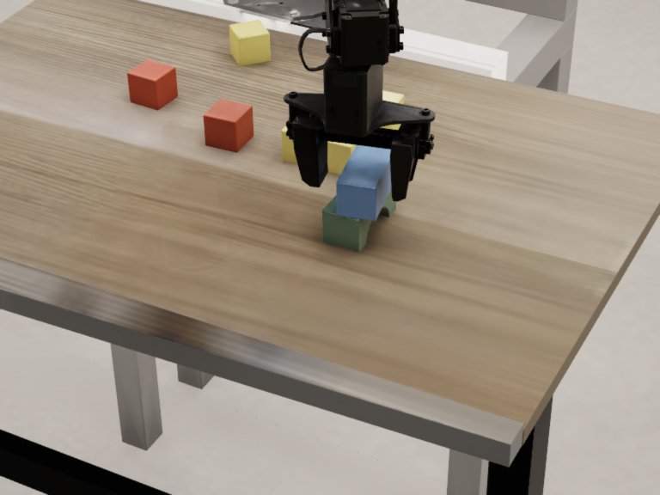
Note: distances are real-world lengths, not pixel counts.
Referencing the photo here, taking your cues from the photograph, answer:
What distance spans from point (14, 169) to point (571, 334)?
1.486ft

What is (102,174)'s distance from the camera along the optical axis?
106.7 centimetres

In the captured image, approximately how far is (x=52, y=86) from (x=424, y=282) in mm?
416

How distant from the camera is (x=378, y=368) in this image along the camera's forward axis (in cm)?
87.4

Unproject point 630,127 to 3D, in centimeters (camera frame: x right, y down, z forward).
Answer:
(24.1, -9.6, 111.5)

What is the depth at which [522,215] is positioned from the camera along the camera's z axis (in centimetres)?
101.3

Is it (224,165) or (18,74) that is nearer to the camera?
(224,165)

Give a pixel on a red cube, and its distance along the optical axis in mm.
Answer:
(227,128), 1081 mm

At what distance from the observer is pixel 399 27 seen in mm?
863

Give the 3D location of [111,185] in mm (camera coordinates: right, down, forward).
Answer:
(-166, -47, 1055)

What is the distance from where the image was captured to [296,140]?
94.0 centimetres

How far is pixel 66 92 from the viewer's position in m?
1.177

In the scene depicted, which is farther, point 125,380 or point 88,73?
point 125,380

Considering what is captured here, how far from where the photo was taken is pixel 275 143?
110.3cm

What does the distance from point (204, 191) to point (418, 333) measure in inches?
9.11

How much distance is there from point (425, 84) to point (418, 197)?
176mm

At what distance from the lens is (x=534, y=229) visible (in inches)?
39.28

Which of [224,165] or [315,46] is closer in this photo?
[224,165]

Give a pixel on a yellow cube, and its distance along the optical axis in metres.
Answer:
(242, 43), 1.197 metres

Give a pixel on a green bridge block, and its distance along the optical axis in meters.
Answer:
(339, 228), 0.974 meters
